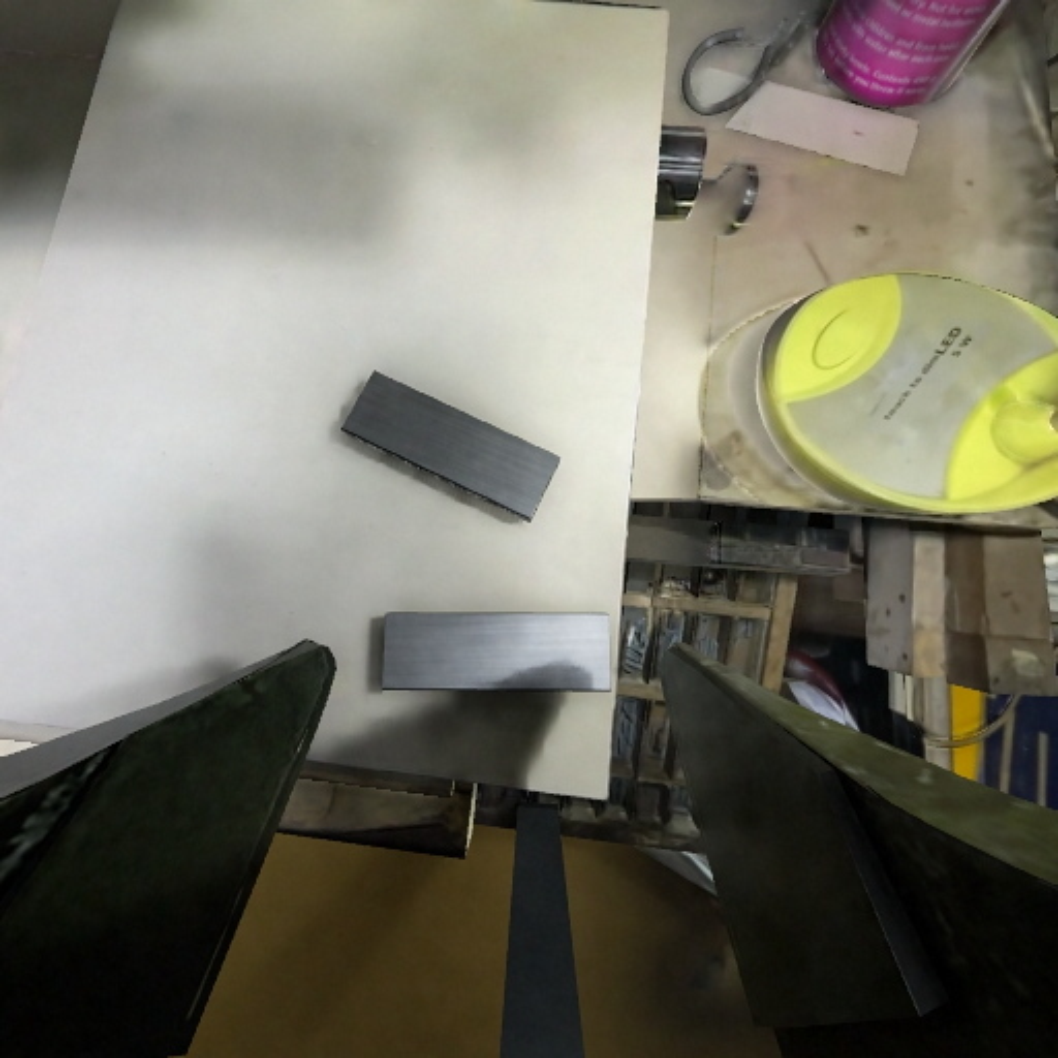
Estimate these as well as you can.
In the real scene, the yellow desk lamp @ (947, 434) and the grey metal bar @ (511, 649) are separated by 27.3cm, point to point.
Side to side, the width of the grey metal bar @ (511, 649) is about 2.3cm.
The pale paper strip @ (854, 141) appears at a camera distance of 29.5cm.
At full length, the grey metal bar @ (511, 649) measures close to 6.9cm.
